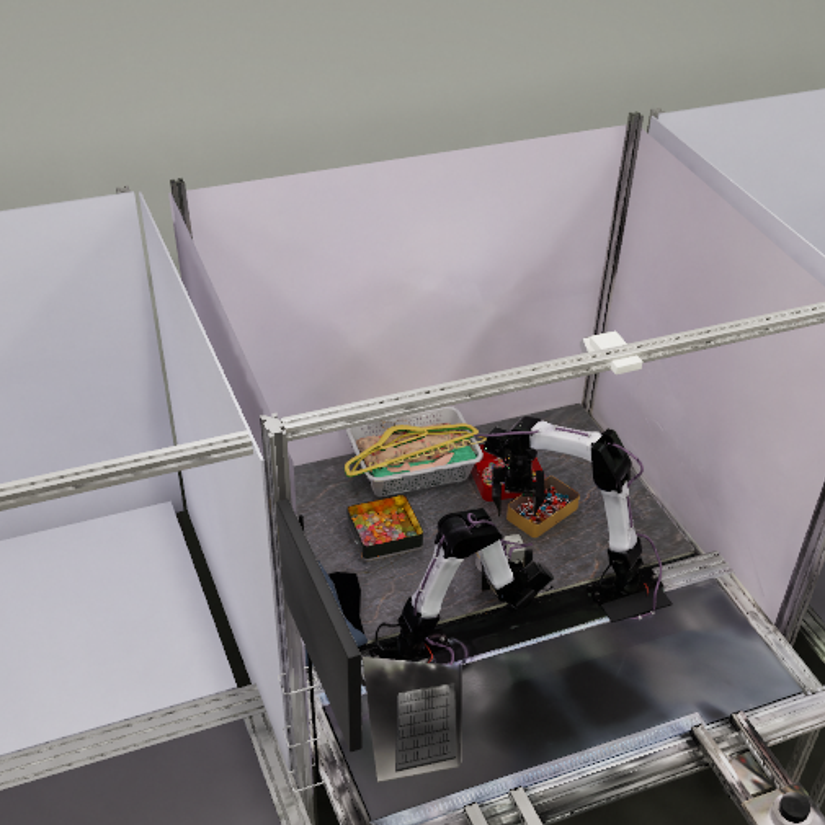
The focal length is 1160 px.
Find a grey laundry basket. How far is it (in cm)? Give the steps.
Pixel: (374, 482)
Edge pixels: (372, 488), (483, 457)
Span in pixels = √((483 − 372)² + (488 − 457)²) = 115 px
Real span ≈ 32.5 cm
Distance = focal length × real span ÷ span in pixels = 1160 × 32.5 ÷ 115 = 327.8 cm
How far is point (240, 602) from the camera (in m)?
2.679
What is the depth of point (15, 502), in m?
1.783
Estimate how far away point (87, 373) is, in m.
2.889
